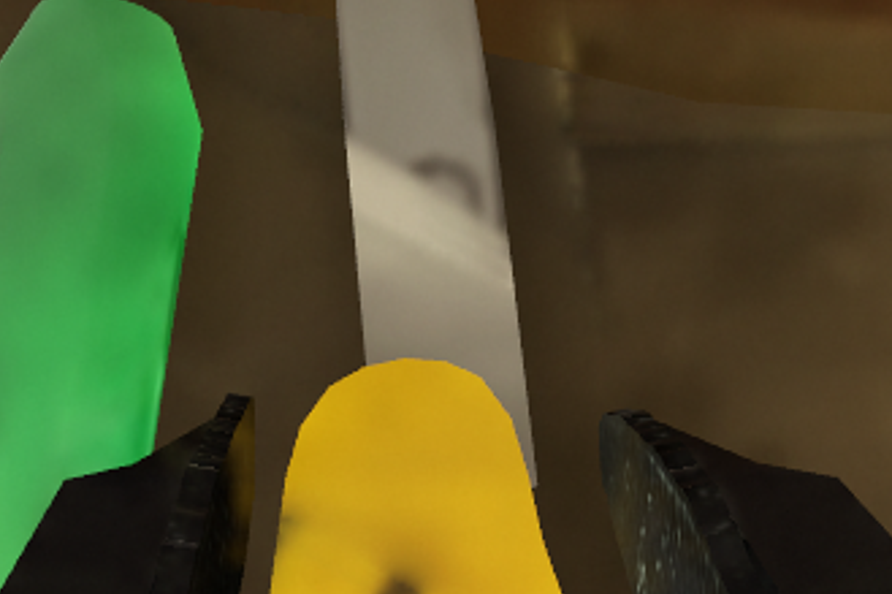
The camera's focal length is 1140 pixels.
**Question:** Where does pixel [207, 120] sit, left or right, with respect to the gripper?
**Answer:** Left

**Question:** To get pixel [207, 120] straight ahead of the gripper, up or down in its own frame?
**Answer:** Up

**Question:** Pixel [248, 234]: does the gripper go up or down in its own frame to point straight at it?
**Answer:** Up

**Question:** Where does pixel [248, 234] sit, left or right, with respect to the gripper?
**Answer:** Left

